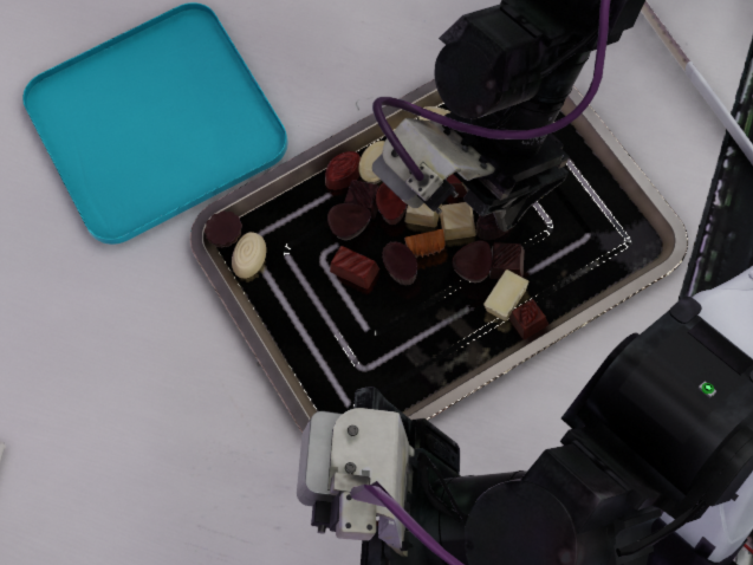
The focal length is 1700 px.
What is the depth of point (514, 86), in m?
1.170
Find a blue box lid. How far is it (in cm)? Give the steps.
Position in the image: (143, 99)
Edges: (58, 170), (250, 71)
Apparent size = √((250 - 58)² + (170 - 71)²) = 216 px
True size ≈ 18.7 cm
Depth = focal length × true size / apparent size = 1700 × 18.7 / 216 = 147.2 cm
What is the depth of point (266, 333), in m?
1.365
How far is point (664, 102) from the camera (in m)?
1.448
